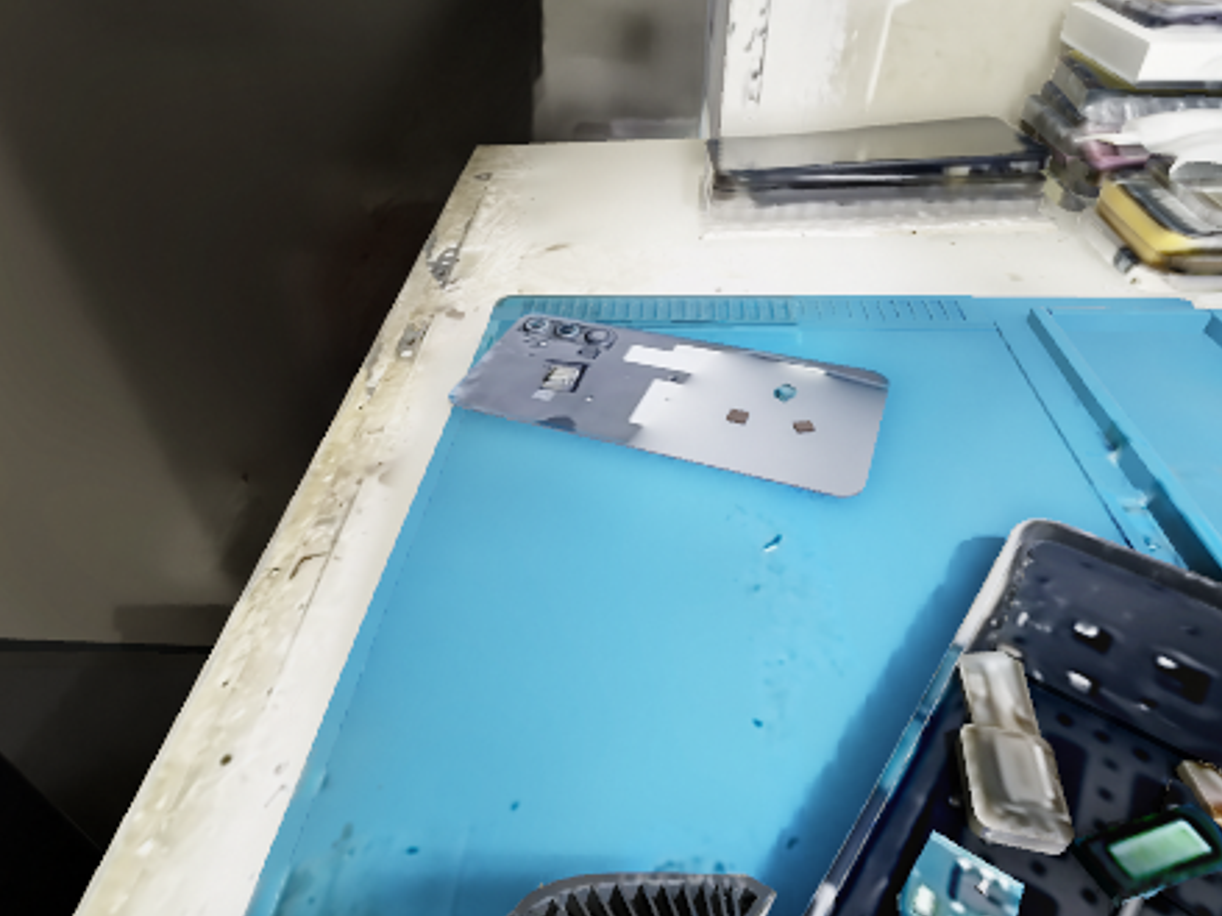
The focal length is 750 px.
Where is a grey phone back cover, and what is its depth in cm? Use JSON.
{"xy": [533, 374], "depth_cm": 29.3}
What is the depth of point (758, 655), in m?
0.191
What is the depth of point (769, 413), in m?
0.262
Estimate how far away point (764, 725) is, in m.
0.176
